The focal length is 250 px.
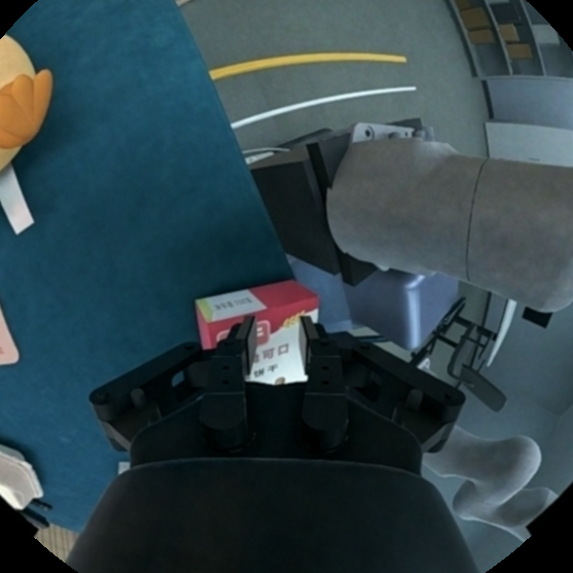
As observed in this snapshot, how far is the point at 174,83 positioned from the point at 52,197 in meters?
0.13

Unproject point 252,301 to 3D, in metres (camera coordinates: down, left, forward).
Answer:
(0.013, 0.029, 0.216)

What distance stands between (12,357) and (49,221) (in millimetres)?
143

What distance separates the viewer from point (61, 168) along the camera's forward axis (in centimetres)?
12.0

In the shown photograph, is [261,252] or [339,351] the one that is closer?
[339,351]

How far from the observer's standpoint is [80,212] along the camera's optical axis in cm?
14.1

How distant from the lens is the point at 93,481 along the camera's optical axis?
0.699 feet

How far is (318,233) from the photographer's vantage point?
278mm

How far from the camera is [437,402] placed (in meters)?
0.07

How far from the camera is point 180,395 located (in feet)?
0.33

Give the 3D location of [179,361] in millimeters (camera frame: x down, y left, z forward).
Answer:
(32, 44, 95)

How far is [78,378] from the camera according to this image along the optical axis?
0.18 metres

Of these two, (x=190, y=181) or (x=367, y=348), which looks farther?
(x=190, y=181)

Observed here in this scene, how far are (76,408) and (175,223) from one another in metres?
0.23

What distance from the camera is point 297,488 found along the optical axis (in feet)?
0.07

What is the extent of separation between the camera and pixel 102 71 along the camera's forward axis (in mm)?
104

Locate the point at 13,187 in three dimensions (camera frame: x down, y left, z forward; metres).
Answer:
(-0.061, 0.180, 0.084)

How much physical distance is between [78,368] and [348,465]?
261 mm

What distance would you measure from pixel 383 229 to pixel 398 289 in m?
0.21

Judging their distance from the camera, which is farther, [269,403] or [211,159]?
[211,159]

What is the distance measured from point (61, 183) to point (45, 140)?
0.04m
